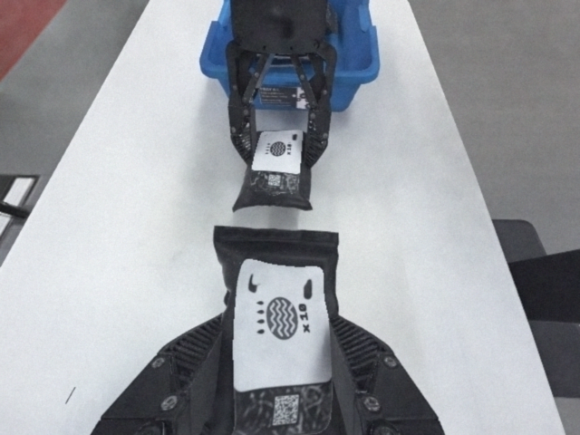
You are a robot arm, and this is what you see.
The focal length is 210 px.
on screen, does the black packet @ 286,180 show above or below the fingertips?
above
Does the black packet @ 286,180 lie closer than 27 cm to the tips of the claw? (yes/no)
yes
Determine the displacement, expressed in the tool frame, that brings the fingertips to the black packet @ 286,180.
0.3 cm to the right, then 10.9 cm up, then 9.6 cm forward
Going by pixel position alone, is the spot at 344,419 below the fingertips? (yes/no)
yes
